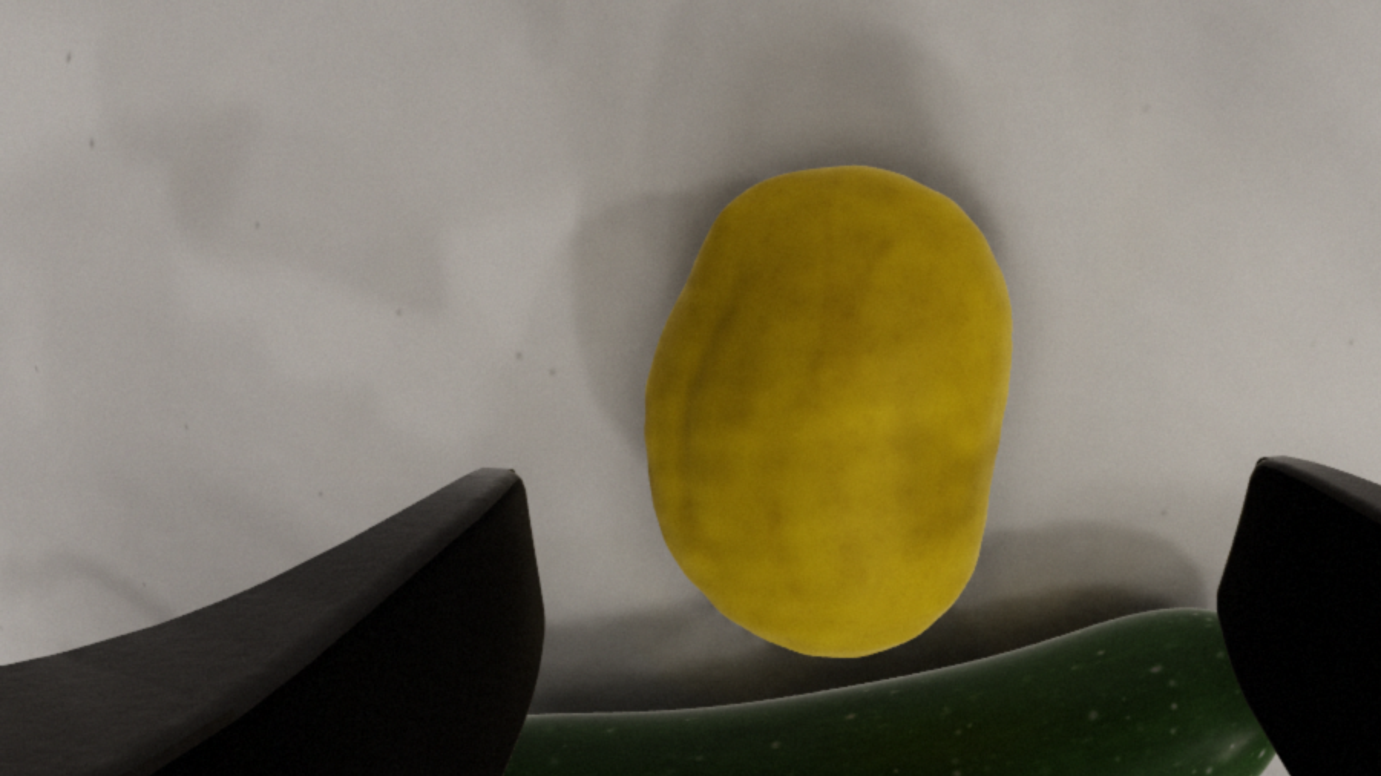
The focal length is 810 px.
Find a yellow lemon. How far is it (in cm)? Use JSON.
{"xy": [836, 379], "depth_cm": 8.2}
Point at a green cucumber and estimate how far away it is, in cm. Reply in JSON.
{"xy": [1073, 715], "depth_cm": 10.7}
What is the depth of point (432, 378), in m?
0.139
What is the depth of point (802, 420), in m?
0.083
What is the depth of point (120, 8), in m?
0.126
